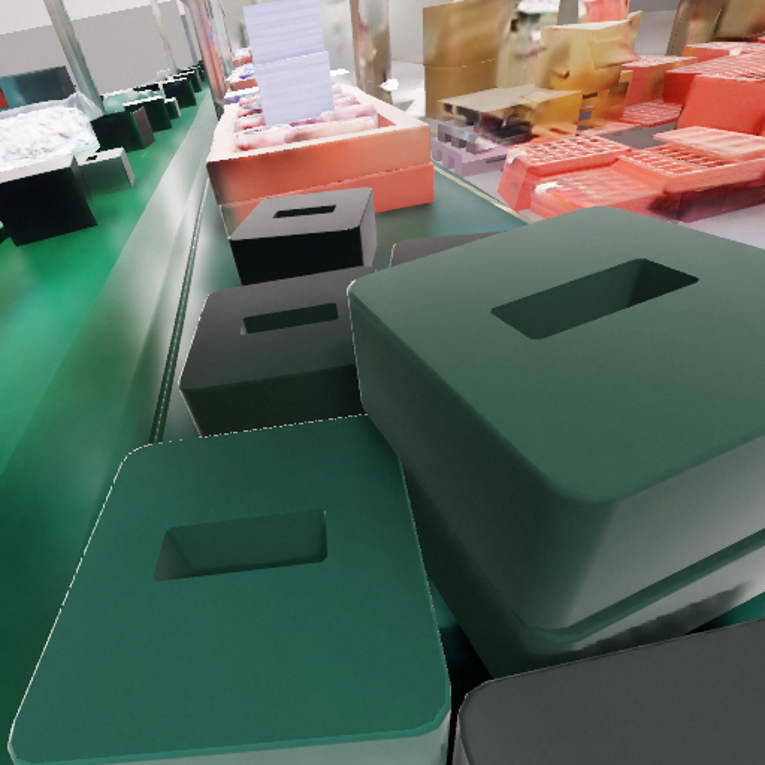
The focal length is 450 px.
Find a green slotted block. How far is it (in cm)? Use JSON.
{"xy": [525, 408], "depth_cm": 9.2}
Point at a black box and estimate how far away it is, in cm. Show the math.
Pixel: (48, 190)
Edges: (30, 164), (50, 237)
Apparent span = √((50 - 30)² + (237 - 164)²) = 76 px
Physical span ≈ 10.5 cm
Depth = focal length × physical span / apparent span = 450 × 10.5 / 76 = 62.2 cm
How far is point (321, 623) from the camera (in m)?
0.12
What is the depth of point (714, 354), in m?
0.10
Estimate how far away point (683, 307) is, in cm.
11.0
